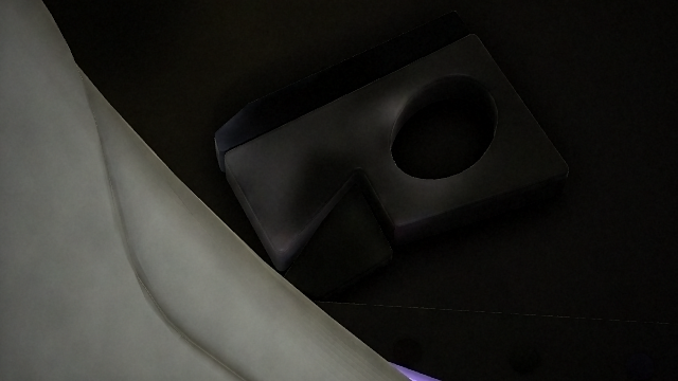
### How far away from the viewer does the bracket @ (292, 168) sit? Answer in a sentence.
Seen from the camera, the bracket @ (292, 168) lies at a depth of 556 millimeters.

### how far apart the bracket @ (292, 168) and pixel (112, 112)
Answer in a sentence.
The segment joining the bracket @ (292, 168) and pixel (112, 112) has a length of 337 millimeters.

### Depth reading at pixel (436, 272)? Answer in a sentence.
Looking through the camera, pixel (436, 272) is about 563 millimeters away.

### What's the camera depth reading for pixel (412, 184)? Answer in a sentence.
Looking through the camera, pixel (412, 184) is about 555 millimeters away.

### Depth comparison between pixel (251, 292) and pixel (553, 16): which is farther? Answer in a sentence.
Between pixel (251, 292) and pixel (553, 16), the one lying at greater depth is pixel (553, 16).

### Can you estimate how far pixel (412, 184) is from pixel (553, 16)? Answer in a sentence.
The actual distance between pixel (553, 16) and pixel (412, 184) is close to 60 millimeters.

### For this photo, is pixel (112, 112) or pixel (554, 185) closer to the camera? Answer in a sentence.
Checking pixel (112, 112) against pixel (554, 185), the one with less depth is pixel (112, 112).

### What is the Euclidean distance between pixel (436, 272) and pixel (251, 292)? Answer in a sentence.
The actual distance between pixel (436, 272) and pixel (251, 292) is close to 335 millimeters.

